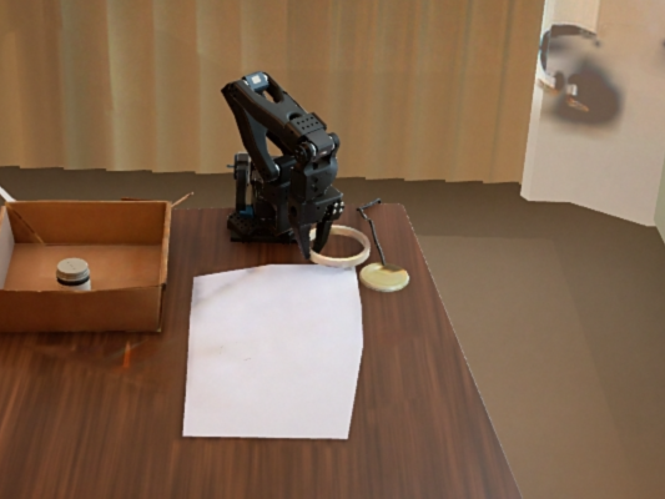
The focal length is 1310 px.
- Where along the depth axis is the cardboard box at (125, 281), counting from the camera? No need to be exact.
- Looks like 1.7 m.
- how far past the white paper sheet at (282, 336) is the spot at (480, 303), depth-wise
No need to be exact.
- By about 1.5 m.
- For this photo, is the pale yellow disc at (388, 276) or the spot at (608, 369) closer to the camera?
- Closer: the pale yellow disc at (388, 276)
